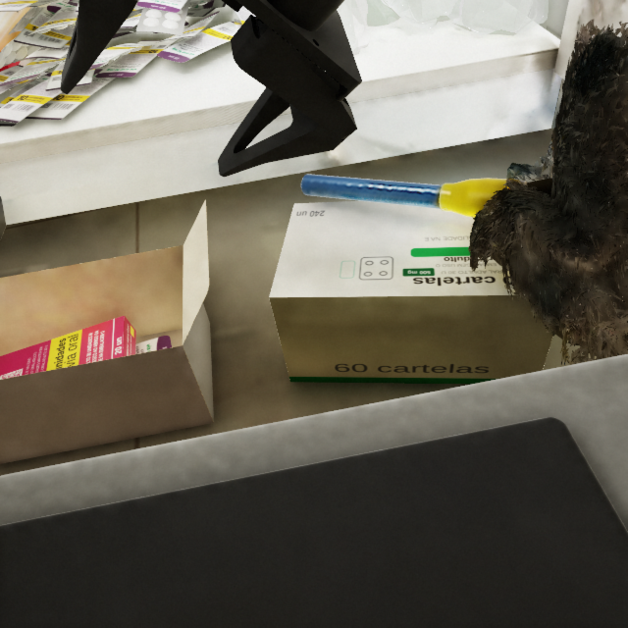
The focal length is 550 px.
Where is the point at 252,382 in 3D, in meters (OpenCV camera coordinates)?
(-0.048, 0.054, 0.434)

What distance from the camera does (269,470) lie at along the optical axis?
0.546 ft

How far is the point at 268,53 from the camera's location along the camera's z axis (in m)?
0.23

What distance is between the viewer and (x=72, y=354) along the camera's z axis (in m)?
0.42

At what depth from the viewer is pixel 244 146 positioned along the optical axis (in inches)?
12.59

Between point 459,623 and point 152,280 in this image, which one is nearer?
point 459,623

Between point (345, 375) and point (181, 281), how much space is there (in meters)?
0.15

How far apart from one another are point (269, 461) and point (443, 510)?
2.12 inches

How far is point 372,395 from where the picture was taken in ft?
1.36

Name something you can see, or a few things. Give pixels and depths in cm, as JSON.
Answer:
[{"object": "feather duster", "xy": [571, 216], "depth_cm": 31.0}, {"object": "loose blister pack", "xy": [185, 50], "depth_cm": 52.5}]

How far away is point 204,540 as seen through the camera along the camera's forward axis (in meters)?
0.14

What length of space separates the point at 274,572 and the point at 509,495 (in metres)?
0.06

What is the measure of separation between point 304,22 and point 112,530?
0.21 metres

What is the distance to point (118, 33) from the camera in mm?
609

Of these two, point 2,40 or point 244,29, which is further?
point 2,40

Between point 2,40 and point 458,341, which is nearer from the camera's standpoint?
point 458,341

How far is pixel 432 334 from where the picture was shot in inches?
14.80

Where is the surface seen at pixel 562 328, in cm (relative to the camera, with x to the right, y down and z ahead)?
(13.5, 0.8, 30.0)
